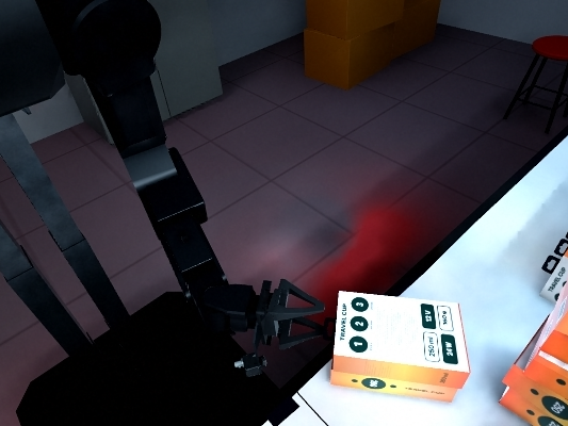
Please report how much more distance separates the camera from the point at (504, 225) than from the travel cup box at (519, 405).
0.309 m
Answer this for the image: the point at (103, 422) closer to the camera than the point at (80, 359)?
nope
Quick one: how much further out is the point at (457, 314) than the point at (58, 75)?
0.182 m
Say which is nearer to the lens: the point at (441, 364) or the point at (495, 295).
the point at (441, 364)
